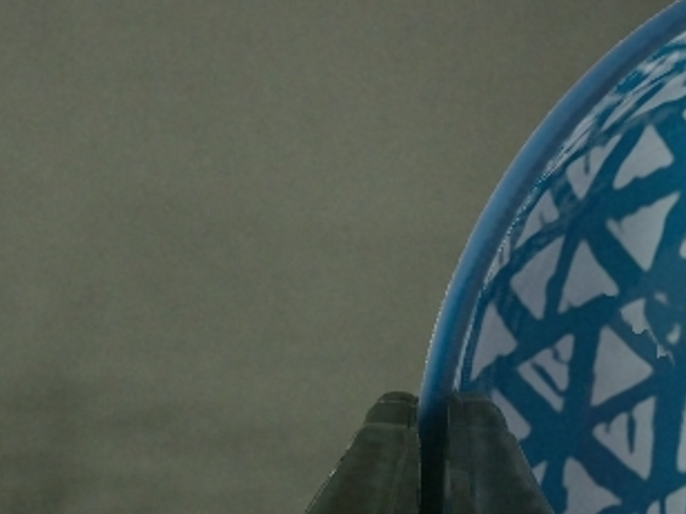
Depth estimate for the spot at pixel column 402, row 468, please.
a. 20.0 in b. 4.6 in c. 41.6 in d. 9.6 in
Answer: b. 4.6 in
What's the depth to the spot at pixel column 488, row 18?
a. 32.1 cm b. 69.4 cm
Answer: a. 32.1 cm
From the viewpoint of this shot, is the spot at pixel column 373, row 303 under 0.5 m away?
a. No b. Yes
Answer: b. Yes
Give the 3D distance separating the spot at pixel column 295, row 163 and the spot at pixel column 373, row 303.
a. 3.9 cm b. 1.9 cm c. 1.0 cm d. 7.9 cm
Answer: a. 3.9 cm
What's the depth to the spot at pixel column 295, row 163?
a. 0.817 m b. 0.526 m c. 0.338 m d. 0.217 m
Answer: c. 0.338 m
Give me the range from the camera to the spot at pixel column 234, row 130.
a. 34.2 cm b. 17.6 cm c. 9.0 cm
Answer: a. 34.2 cm
